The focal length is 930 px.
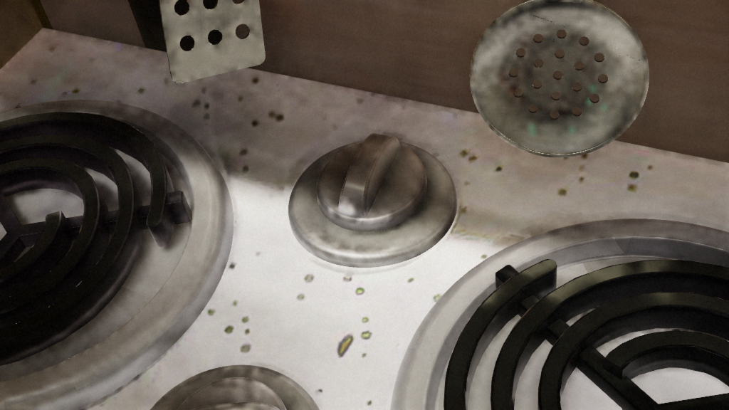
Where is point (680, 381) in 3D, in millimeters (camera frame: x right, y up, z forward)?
(82, -46, 241)

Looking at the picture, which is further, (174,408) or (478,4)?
(478,4)

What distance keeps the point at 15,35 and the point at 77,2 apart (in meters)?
0.032

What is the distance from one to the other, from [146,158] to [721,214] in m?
0.183

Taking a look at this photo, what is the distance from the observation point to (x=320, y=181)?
11.73 inches

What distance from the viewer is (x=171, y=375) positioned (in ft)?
0.881

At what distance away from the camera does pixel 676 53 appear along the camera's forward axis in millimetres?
274

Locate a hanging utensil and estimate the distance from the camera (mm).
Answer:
(541, 139), 231 mm

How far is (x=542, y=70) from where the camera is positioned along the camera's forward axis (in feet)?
0.732

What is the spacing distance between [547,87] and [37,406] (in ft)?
0.536

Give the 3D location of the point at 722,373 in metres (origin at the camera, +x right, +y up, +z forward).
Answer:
(0.090, -0.042, 0.234)

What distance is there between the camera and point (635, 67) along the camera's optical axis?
0.707ft

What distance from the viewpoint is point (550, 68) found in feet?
0.730

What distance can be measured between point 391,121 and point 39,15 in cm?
16.9

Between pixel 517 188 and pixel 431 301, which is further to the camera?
pixel 517 188

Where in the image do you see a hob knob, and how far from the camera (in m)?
[354,190], 0.283 m

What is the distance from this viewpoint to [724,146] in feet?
0.958

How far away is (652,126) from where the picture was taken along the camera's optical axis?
298 mm

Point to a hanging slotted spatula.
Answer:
[206, 20]

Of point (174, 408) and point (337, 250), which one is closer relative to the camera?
point (174, 408)
